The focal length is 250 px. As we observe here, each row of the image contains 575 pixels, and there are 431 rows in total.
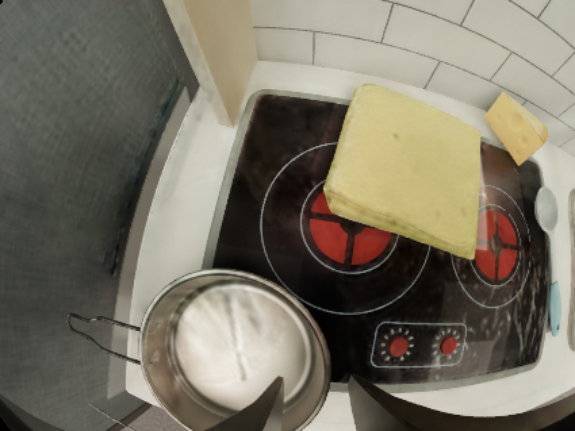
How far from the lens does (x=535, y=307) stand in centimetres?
11.9

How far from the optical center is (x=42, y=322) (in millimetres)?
116

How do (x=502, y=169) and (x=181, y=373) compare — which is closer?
(x=181, y=373)

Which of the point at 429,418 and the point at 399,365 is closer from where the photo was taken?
the point at 429,418

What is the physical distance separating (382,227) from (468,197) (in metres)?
0.069

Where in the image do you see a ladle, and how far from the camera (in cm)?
[549,203], 13.1 cm

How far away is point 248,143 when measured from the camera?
0.159 metres

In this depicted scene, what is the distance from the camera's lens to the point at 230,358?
0.413 feet

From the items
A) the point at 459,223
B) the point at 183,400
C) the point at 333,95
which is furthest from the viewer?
the point at 333,95

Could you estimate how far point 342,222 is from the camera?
144 millimetres

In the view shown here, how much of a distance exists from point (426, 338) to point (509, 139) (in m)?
0.176

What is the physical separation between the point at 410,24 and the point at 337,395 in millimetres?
243

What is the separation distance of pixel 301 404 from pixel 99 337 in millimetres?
215

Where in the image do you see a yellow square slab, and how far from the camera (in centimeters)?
[411,169], 14.3 centimeters

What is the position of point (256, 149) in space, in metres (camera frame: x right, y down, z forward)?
(-0.020, -0.043, 0.158)

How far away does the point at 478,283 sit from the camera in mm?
129

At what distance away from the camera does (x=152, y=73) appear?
212 mm

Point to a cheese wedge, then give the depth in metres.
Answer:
(524, 126), 0.126 metres

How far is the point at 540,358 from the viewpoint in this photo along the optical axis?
10.6cm

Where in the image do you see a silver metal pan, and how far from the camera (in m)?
(227, 328), 0.130 m

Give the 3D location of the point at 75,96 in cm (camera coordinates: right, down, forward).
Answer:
(-16.4, -8.9, 12.7)
